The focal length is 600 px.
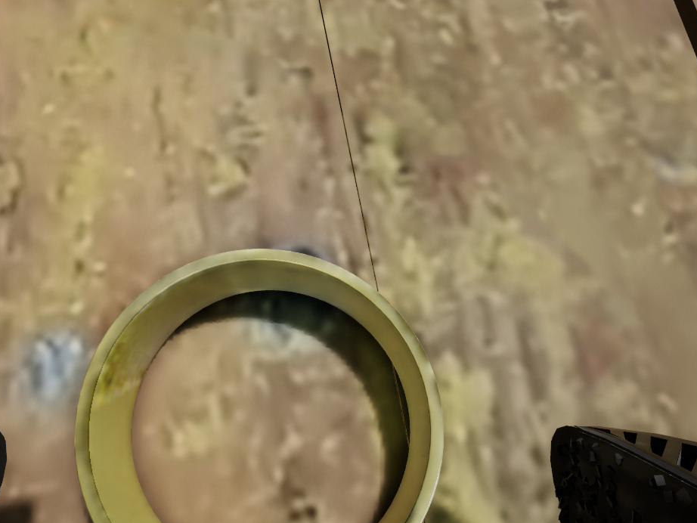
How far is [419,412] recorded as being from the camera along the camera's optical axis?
0.10 metres

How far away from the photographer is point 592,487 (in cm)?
6.3

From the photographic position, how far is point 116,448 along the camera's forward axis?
0.09 m

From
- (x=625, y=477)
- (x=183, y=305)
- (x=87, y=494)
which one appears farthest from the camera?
(x=183, y=305)

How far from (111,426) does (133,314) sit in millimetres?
19

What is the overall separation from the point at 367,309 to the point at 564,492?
1.58 inches

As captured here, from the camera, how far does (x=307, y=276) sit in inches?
3.83

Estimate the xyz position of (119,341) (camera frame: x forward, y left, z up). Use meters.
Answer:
(0.088, 0.034, -0.012)

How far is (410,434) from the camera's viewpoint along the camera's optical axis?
104mm

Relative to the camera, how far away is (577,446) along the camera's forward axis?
66mm

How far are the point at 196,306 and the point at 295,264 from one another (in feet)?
0.08

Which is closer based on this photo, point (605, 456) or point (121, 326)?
point (605, 456)

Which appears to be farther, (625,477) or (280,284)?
(280,284)

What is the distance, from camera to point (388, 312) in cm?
9.1

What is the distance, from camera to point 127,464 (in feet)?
0.32

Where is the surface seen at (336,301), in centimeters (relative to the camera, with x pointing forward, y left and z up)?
(10.5, 0.2, -0.7)

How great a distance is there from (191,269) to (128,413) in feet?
0.10

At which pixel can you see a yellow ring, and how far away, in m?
(171,301), 0.095 m
